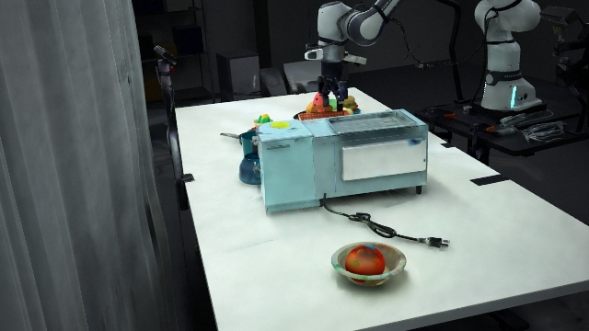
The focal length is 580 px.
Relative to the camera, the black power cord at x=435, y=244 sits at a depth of 1.34 m.
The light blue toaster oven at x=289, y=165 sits 1.52 m from the camera.
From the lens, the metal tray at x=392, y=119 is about 1.65 m away.
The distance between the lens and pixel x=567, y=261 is 1.26 m.
